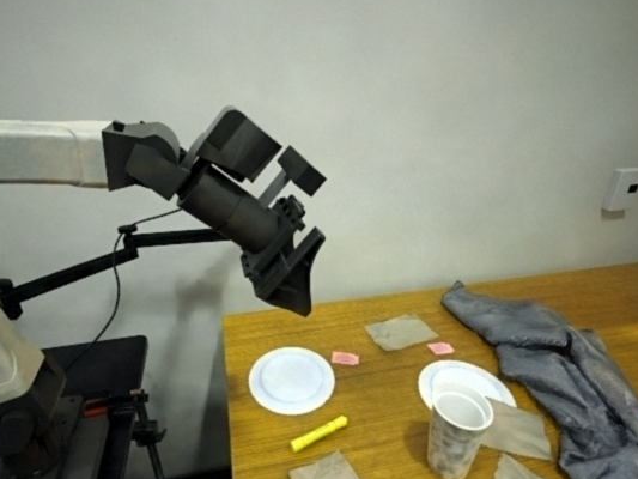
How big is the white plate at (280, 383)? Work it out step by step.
True size ≈ 18.7 cm
Edge pixels: (248, 380), (334, 380)
Apparent size = 334 − 248 = 86 px
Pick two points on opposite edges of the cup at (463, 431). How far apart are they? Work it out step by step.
True size ≈ 8.3 cm
Edge pixels: (429, 429), (484, 433)
Apparent size = √((484 − 429)² + (433 − 429)²) = 55 px
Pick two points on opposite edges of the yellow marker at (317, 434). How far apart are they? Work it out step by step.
True size ≈ 9.4 cm
Edge pixels: (290, 448), (336, 425)
Apparent size = √((336 − 290)² + (448 − 425)²) = 51 px
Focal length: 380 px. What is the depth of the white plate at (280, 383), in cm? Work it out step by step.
Distance = focal length × true size / apparent size = 380 × 18.7 / 86 = 82.6 cm
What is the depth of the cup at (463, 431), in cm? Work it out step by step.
Distance = focal length × true size / apparent size = 380 × 8.3 / 55 = 57.3 cm
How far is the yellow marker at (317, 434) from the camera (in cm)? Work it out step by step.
Distance = focal length × true size / apparent size = 380 × 9.4 / 51 = 70.0 cm
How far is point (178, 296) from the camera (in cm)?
101.4
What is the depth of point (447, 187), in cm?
104.2
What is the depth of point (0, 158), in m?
0.333
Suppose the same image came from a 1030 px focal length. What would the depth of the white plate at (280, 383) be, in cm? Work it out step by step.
Distance = focal length × true size / apparent size = 1030 × 18.7 / 86 = 224.0 cm
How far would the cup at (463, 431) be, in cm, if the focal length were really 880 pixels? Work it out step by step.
Distance = focal length × true size / apparent size = 880 × 8.3 / 55 = 132.8 cm
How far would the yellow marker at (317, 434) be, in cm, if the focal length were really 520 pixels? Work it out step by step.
Distance = focal length × true size / apparent size = 520 × 9.4 / 51 = 95.8 cm
